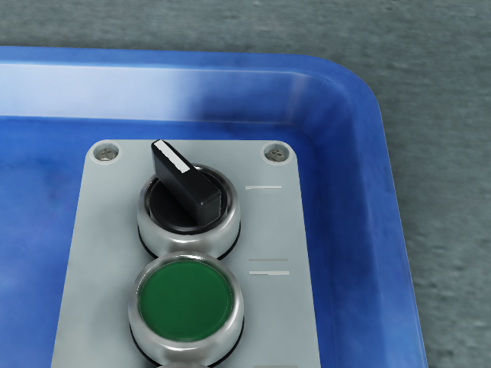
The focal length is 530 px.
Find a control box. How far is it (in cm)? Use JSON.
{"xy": [214, 260], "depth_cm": 13.4}
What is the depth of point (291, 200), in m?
0.159
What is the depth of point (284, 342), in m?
0.135
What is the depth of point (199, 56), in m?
0.260
